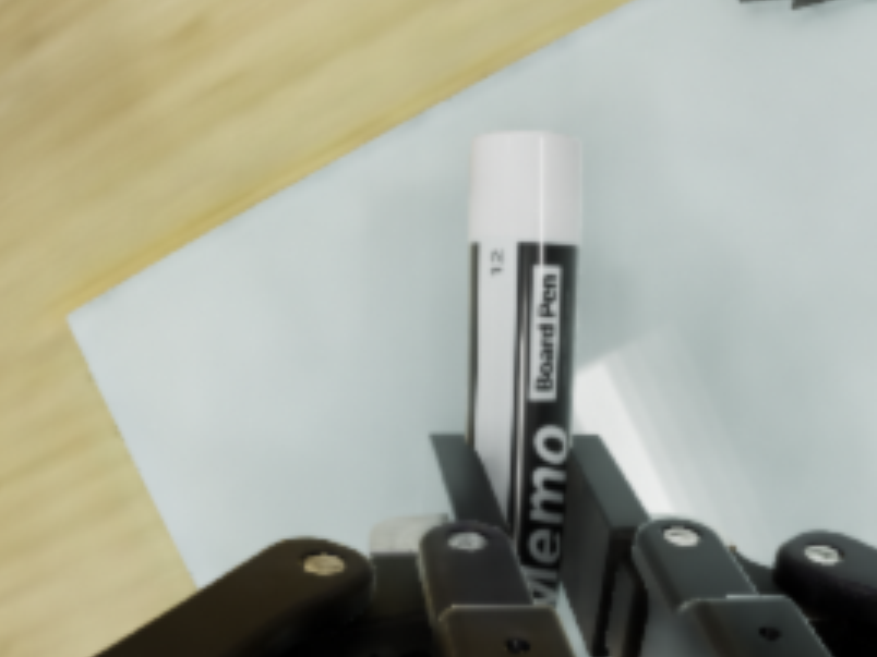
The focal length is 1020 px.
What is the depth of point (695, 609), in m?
0.100
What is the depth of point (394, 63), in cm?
20.2
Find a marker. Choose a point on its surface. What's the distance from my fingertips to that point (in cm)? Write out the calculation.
Where the fingertips would meet: at (511, 486), depth ≈ 16.9 cm
Marker: at (505, 429), depth ≈ 15.4 cm
Forward = object depth − fingertip depth = 15.4 − 16.9 = -1.5 cm
Right of the fingertips ≈ -0.4 cm
Down from the fingertips ≈ -1.1 cm
Total distance = √(forward² + right² + down²) = √((-1.5)² + (-0.4)² + (-1.1)²) = 1.9 cm
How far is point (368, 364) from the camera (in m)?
0.200
